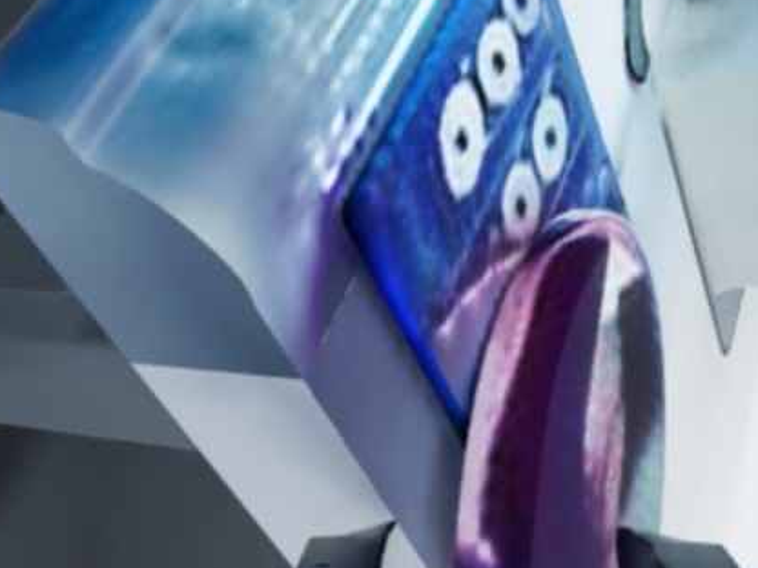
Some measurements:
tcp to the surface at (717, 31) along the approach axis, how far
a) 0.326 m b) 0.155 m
b) 0.155 m
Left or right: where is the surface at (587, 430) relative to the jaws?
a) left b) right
b) right
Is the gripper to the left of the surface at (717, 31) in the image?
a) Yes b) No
a) Yes
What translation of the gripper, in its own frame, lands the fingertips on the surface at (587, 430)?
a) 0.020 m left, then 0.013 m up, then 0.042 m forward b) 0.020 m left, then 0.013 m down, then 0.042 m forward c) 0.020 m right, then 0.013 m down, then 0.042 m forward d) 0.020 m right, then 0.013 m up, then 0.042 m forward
d) 0.020 m right, then 0.013 m up, then 0.042 m forward
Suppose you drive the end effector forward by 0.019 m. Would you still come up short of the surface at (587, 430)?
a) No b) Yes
b) Yes
